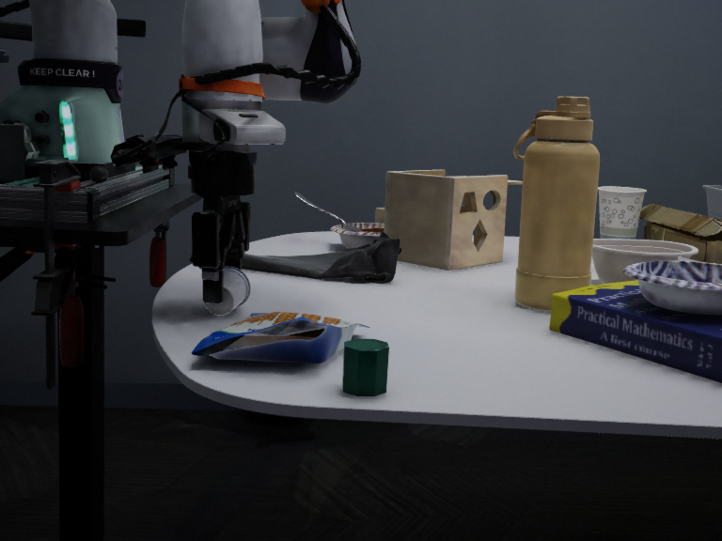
What distance is the spot at pixel (277, 41) from the camera at in metres?
Approximately 1.01 m.
Along the viewing direction, how far away is the beige water bottle at (554, 255) in metres?
Approximately 1.08 m.
I'd like to know which is nearer the camera: the spot at pixel (486, 105) or the patterned bowl at (681, 289).
The patterned bowl at (681, 289).
The wooden shape sorter cube at (436, 208) is how far from the camera in metres?
Approximately 1.36 m.
What's the distance from my viewpoint to the spot at pixel (102, 489) in metres?
Approximately 1.37 m.
In this picture, how far from the camera is the blue snack bag at (285, 350) in metres?
Approximately 0.82 m.
